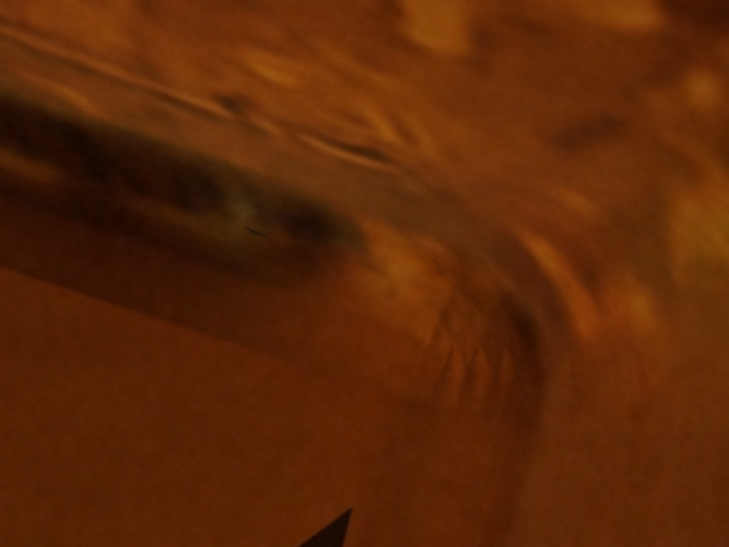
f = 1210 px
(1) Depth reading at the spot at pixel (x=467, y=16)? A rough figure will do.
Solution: approximately 0.15 meters
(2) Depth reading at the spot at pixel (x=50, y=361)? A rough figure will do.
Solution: approximately 0.29 meters
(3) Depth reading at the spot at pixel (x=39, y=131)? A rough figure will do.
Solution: approximately 0.27 meters
